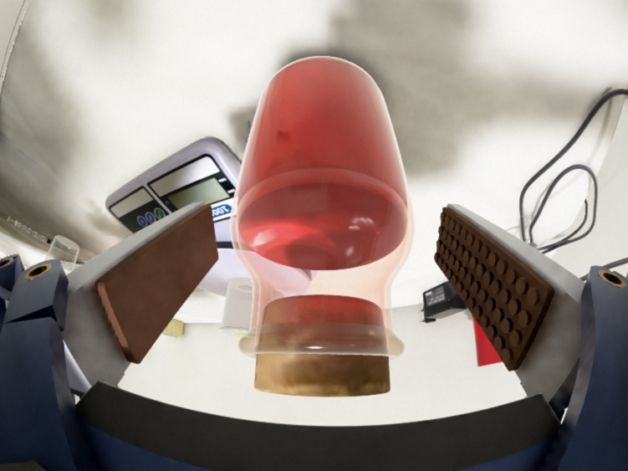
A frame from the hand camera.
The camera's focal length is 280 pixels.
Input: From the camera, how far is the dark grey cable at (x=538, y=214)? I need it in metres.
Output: 0.204
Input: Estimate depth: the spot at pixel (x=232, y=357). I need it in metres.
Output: 0.631
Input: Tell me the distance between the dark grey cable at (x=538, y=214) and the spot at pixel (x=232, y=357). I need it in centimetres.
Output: 68.8
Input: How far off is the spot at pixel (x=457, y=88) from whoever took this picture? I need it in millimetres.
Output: 124
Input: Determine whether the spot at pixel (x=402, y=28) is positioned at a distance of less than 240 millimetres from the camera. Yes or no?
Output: yes
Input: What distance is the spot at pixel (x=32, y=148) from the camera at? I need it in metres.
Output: 0.148
